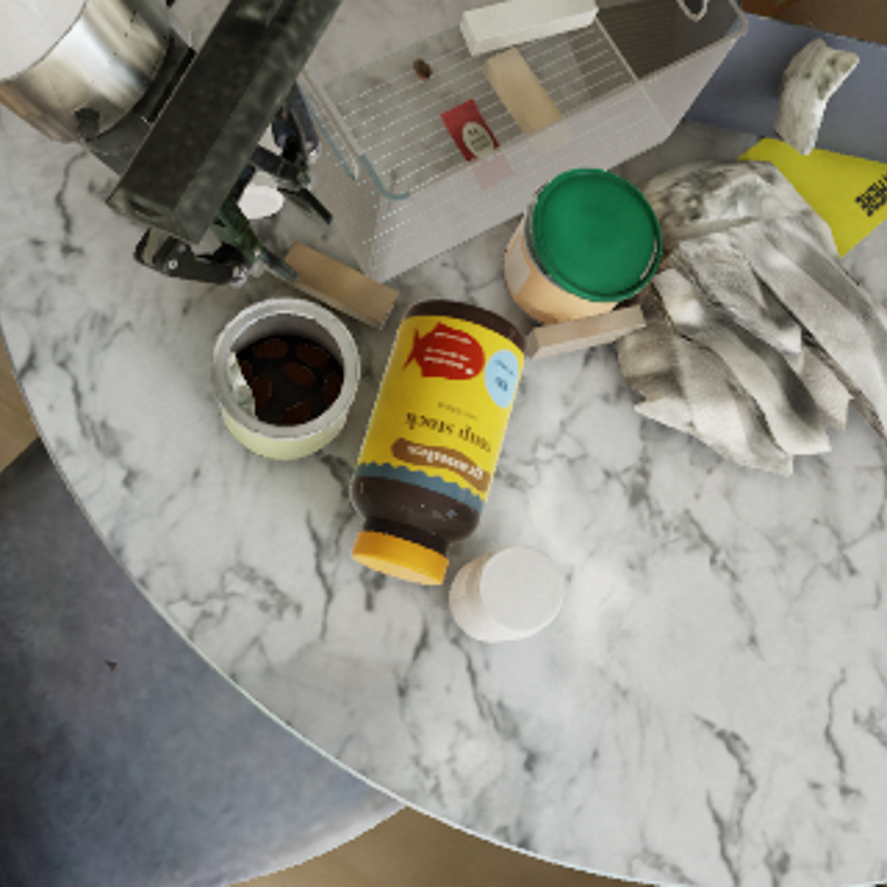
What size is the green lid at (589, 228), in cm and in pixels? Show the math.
True span ≈ 8.7 cm
Opposite edges: (546, 185), (645, 285)
Span in the image = √((645 − 546)² + (285 − 185)²) = 141 px
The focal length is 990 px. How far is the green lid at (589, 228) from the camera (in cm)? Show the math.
Depth = focal length × true span / span in the image = 990 × 8.7 / 141 = 61.1 cm
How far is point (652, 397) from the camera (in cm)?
65.0
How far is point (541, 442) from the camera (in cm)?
65.1
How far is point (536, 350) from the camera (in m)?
0.645
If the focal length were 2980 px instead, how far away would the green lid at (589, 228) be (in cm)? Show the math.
Depth = focal length × true span / span in the image = 2980 × 8.7 / 141 = 183.9 cm
